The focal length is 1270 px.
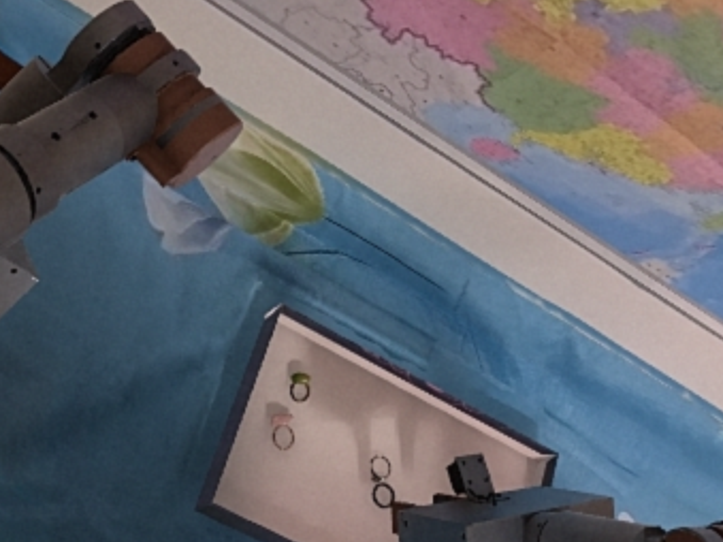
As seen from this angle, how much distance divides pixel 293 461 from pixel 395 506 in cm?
9.6

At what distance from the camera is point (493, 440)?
3.881 ft

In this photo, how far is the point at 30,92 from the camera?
72.2 centimetres

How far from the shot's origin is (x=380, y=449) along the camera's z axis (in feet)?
3.666

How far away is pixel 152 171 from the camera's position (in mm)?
708

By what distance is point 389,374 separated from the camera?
1.133 meters

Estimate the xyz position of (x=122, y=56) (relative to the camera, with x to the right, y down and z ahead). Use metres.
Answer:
(-0.133, -0.119, 0.711)

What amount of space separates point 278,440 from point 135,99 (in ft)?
1.452

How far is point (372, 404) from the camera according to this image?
1128mm

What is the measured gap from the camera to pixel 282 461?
41.90 inches

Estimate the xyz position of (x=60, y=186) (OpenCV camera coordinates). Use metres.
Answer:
(-0.156, -0.044, 0.659)

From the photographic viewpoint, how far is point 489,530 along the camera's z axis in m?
0.902

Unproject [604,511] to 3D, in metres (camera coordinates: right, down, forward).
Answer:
(0.184, 0.182, 0.965)

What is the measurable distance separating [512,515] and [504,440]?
267mm

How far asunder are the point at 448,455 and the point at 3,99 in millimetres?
575

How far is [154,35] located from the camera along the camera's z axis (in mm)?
724
